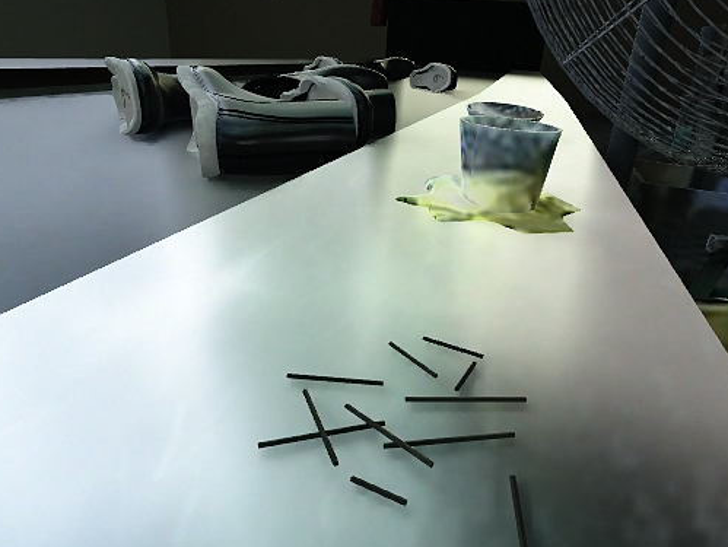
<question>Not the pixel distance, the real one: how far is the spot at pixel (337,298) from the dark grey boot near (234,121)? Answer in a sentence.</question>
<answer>It comes to 33.7 cm.</answer>
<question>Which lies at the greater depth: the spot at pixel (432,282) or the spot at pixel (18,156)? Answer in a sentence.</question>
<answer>It's the spot at pixel (18,156).</answer>
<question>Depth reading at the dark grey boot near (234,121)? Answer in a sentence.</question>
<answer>That's 48.0 cm.</answer>
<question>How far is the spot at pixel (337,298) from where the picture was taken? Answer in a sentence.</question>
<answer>Its depth is about 19.1 cm.</answer>
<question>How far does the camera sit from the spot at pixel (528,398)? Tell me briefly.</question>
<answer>Looks like 13.9 cm.</answer>
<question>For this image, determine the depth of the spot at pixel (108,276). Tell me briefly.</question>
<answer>Depth: 19.9 cm.</answer>
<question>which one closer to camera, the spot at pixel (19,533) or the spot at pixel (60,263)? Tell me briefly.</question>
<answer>Should be the spot at pixel (19,533).</answer>
